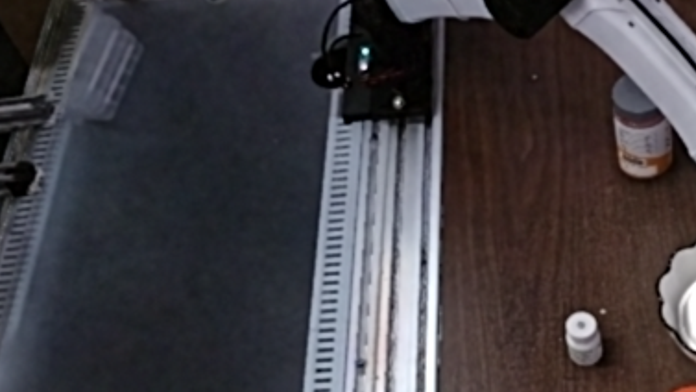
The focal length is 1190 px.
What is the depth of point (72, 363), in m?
1.25
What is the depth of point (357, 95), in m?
1.35
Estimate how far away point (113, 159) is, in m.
1.41
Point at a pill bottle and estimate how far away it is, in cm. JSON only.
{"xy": [637, 161], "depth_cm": 117.5}
